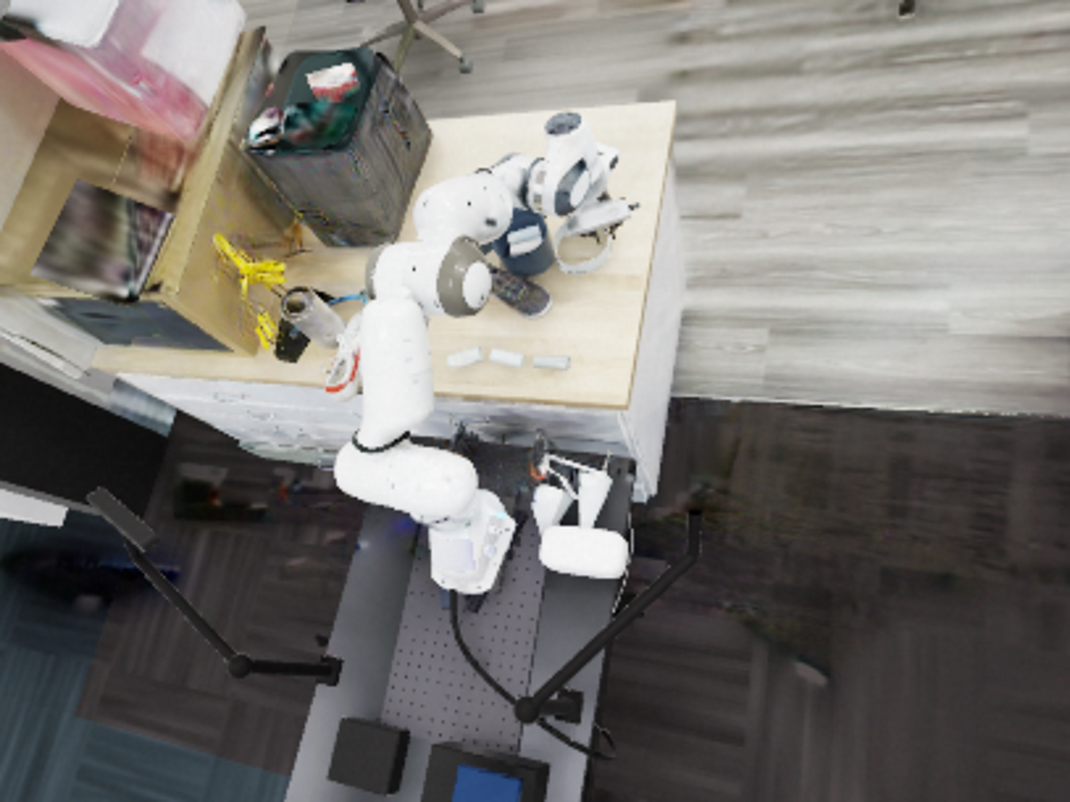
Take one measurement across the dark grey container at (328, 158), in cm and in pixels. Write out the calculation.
Real size ≈ 42.1 cm
Edge pixels: (284, 197), (409, 89)
Apparent size = sqrt((409 - 284)^2 + (197 - 89)^2) = 165 px
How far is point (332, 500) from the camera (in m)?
2.59
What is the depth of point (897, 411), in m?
2.08
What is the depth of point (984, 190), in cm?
221.7
